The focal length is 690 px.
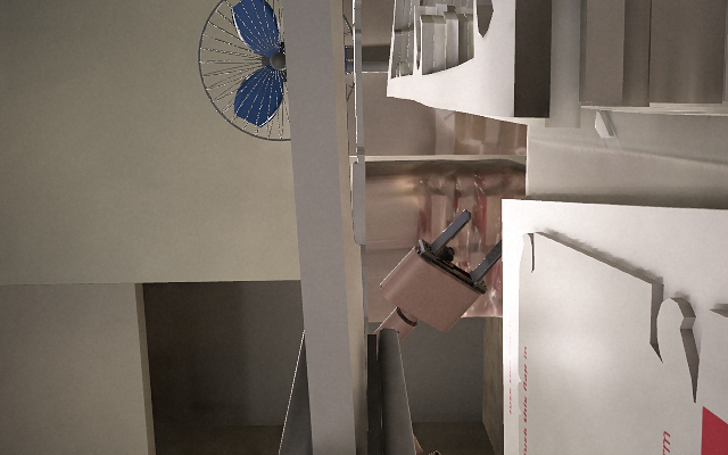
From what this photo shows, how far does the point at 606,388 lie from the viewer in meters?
0.470

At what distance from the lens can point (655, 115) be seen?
0.439 m

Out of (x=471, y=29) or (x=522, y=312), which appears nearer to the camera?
(x=471, y=29)

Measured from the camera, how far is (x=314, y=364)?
4.58 inches

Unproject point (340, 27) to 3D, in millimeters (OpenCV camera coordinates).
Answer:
(-4, -35, 119)

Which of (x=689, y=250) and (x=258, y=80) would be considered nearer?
(x=689, y=250)

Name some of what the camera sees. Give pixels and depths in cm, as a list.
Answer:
- stand fan (256,98): 203.7 cm
- small cardboard scrap (605,133): 51.5 cm

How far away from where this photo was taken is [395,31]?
2.514 ft

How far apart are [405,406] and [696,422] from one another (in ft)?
0.915

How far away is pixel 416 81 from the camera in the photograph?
1.626ft

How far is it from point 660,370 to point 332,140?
0.341m

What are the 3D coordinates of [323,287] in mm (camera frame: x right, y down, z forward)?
(-7, 10, 114)

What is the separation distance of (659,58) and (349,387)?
0.100 m

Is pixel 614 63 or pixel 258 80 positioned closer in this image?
pixel 614 63

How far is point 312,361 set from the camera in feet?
0.382

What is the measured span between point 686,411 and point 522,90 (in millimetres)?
278

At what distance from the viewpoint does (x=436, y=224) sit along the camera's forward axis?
81.95 inches

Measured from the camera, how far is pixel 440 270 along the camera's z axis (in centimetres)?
112.8
